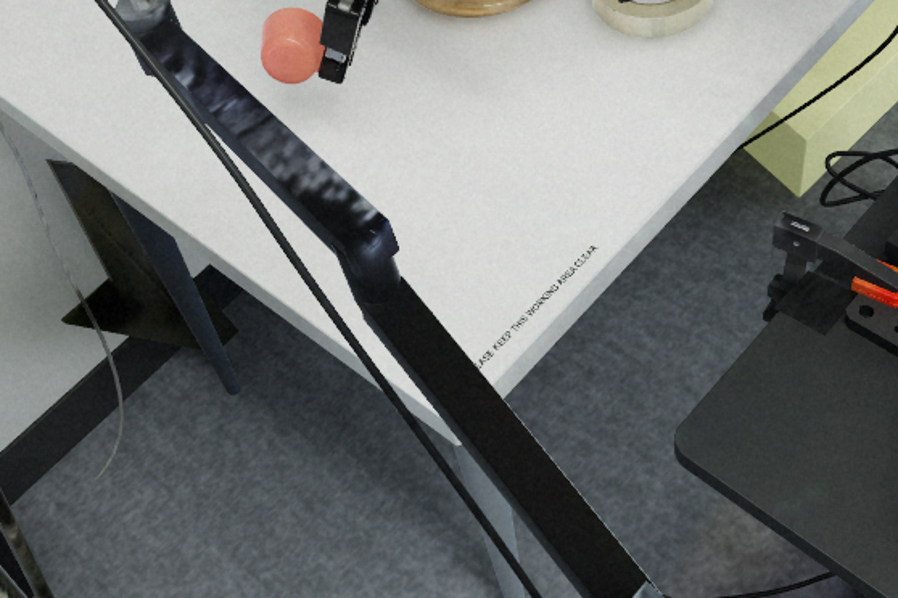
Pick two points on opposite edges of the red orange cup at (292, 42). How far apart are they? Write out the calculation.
Actual size ~ 6.2 cm
Edge pixels: (292, 8), (292, 83)
Size in the image = 83 - 8 = 75 px
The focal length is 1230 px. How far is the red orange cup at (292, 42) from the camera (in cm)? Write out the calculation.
Depth = focal length * actual size / size in the image = 1230 * 6.2 / 75 = 101.7 cm
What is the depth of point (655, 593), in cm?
39.6
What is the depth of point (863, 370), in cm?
87.5
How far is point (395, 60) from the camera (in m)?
1.176
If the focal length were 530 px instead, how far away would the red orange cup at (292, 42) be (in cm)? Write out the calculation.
Depth = focal length * actual size / size in the image = 530 * 6.2 / 75 = 43.8 cm
